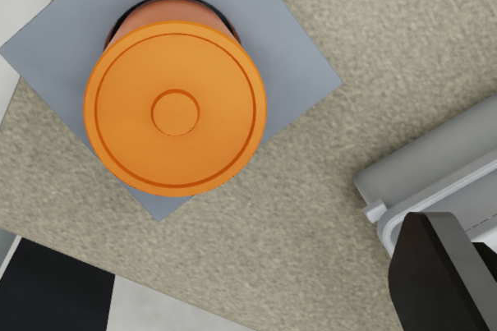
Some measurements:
Straight-line range from the fingertips to the orange cylinder at (x=146, y=131): 4.0cm.
Pixel (x=80, y=94) lies ahead of the gripper tips, along the gripper axis, by 9.5cm.
The axial distance from the jaws to pixel (x=374, y=112) is 16.6cm.
